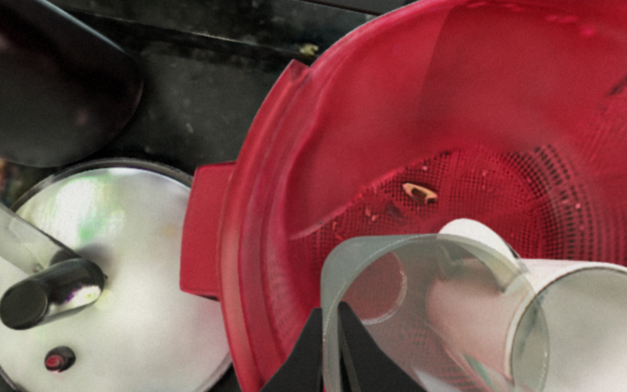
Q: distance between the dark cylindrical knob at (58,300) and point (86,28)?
approx. 13.6 centimeters
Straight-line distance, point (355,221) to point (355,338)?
approx. 14.0 centimeters
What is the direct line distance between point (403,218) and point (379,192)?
approx. 2.5 centimeters
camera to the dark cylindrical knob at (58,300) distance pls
approx. 14.6 centimeters
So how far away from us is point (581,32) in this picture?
approx. 16.0 centimeters
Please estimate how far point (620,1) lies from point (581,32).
approx. 2.4 centimeters
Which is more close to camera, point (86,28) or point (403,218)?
point (86,28)
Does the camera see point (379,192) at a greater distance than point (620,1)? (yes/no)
yes
